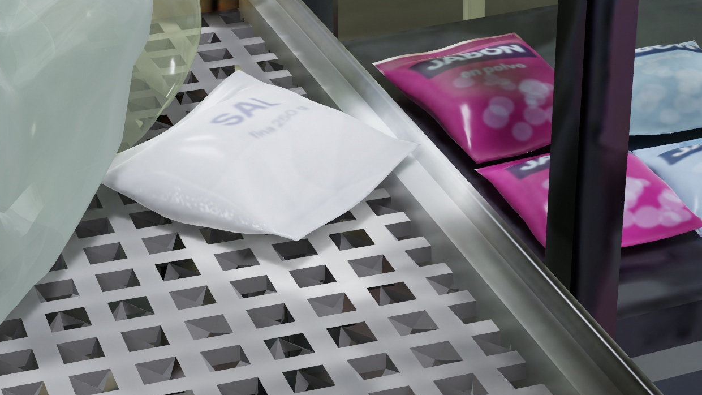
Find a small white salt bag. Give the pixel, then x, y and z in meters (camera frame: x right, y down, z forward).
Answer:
[291, 169], at (-0.022, -0.010, 0.689)

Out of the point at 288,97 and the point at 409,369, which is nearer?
the point at 409,369

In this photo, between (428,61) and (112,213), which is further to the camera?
(428,61)

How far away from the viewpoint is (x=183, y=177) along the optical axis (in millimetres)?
690

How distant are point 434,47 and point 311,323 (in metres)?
1.065

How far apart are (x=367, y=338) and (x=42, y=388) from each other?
1.858ft

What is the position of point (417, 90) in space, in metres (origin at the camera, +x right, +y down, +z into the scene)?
(0.054, -0.087, 1.527)

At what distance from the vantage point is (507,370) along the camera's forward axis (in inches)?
24.20

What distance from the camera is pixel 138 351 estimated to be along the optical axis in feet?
2.063

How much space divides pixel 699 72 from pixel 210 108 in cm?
87.3

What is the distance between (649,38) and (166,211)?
1062 mm

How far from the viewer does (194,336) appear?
644 mm

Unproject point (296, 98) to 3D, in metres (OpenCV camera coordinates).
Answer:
(-0.022, -0.039, 0.744)

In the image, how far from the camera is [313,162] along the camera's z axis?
0.697 metres

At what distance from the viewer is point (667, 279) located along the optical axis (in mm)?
1287

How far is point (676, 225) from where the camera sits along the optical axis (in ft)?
4.359

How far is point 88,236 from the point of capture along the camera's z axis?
711mm

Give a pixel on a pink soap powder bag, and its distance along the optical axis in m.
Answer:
(492, 90), 1.485 m

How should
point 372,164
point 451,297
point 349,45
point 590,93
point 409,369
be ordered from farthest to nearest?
point 349,45 → point 590,93 → point 372,164 → point 451,297 → point 409,369
